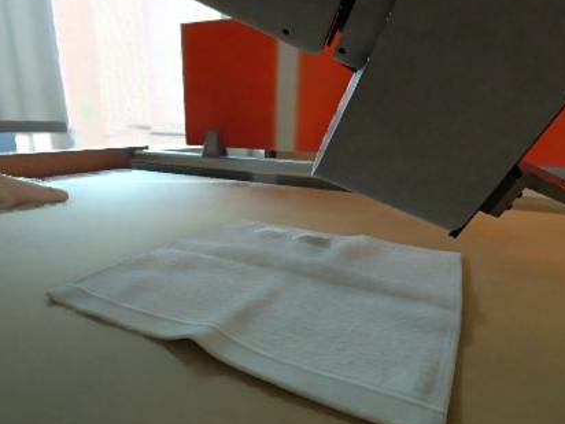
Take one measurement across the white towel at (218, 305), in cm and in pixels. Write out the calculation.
True size ≈ 30.5 cm
Edge pixels: (76, 279), (457, 349)
Apparent size = √((457 − 76)² + (349 − 279)²) = 387 px
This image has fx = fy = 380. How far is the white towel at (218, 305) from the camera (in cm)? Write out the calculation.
Depth = focal length × true size ÷ apparent size = 380 × 30.5 ÷ 387 = 29.9 cm
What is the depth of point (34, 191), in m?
0.626
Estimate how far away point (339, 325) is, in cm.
27.3
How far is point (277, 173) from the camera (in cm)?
93.1
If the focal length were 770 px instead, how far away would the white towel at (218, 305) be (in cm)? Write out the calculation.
Depth = focal length × true size ÷ apparent size = 770 × 30.5 ÷ 387 = 60.7 cm
